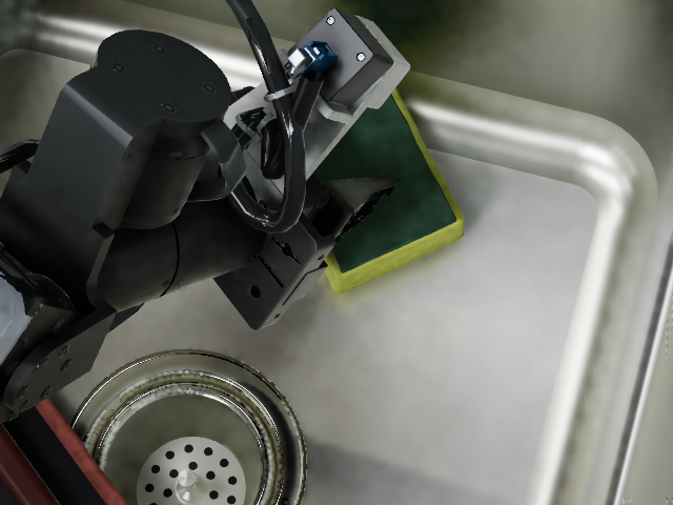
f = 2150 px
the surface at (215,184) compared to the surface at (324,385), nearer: The surface at (215,184).
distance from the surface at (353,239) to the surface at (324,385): 72 millimeters.
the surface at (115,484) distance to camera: 1038 millimeters.
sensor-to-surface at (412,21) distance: 1010 millimeters.
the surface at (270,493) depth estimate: 1017 millimeters.
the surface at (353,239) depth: 1027 millimeters.
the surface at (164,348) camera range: 1042 millimeters.
